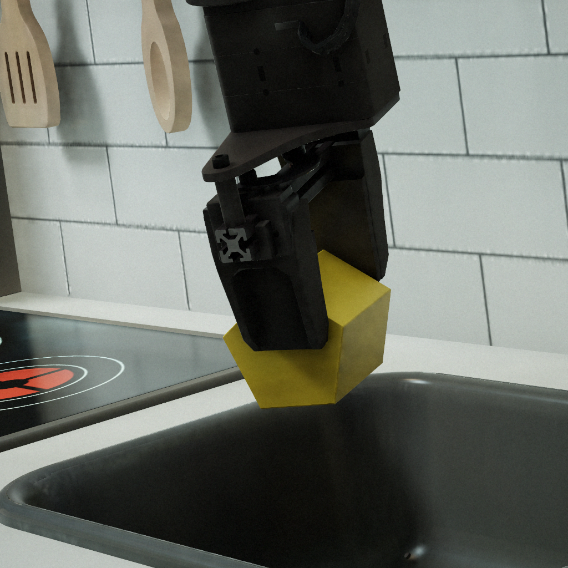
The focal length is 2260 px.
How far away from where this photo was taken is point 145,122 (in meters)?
1.010

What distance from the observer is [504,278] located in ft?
2.766

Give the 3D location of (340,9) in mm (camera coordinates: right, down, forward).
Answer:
(16, -77, 637)

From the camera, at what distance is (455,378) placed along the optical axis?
2.581ft

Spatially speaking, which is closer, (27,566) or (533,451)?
(27,566)

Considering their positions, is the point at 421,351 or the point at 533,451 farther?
the point at 421,351

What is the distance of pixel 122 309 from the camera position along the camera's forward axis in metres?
1.041

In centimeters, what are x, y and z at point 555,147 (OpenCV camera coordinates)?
(9.7, -4.8, 80.6)

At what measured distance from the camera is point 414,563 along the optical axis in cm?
79.1

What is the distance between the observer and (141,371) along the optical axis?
0.882m

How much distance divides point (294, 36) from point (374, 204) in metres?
0.078

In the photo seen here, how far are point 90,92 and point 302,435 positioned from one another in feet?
0.979

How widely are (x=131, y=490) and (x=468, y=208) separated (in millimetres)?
183

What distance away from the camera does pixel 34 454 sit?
78.6 cm

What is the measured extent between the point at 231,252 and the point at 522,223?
0.216 metres

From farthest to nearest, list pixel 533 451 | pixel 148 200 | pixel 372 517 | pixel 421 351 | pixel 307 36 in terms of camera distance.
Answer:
pixel 148 200
pixel 421 351
pixel 372 517
pixel 533 451
pixel 307 36

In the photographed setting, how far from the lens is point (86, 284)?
1.078m

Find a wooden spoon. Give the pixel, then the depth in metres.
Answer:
[172, 94], 0.941 metres
